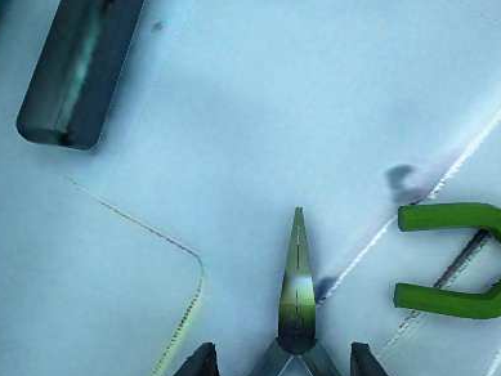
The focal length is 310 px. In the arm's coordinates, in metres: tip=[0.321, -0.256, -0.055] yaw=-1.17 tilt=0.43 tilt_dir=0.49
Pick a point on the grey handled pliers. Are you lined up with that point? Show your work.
Grey handled pliers: at (296, 292)
Where the gripper would land: (286, 341)
Error right in the picture ≈ 0.004 m
Error up in the picture ≈ 0.017 m
Picture right, in the arm's axes = (cos(yaw), sin(yaw)) = (cos(-1.17), sin(-1.17)) = (0.390, -0.921)
Picture up, in the arm's axes = (-sin(yaw), cos(yaw)) = (0.921, 0.390)
Move = error right × picture right + error up × picture up = 0.004 × (0.390, -0.921) + 0.017 × (0.921, 0.390) = (0.017, 0.003) m
Goal = tip + move = (0.321, -0.256) + (0.017, 0.003) = (0.338, -0.253) m
Distance to move = √(0.017² + 0.003²) = 0.017 m
Lined up (within 0.02 m)? 0.017 < 0.02, so yes
